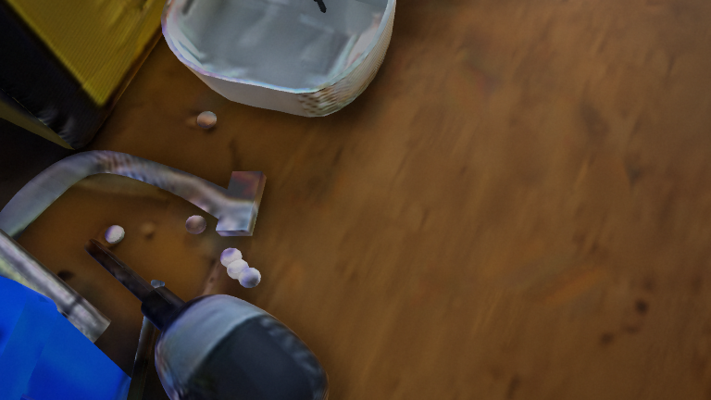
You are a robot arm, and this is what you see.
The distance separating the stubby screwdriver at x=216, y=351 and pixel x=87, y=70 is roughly 0.12 m.
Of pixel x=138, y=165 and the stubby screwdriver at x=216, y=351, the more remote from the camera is pixel x=138, y=165.
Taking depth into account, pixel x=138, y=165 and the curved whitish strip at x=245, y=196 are 0.04 m apart.
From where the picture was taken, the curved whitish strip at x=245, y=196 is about 0.26 m away.
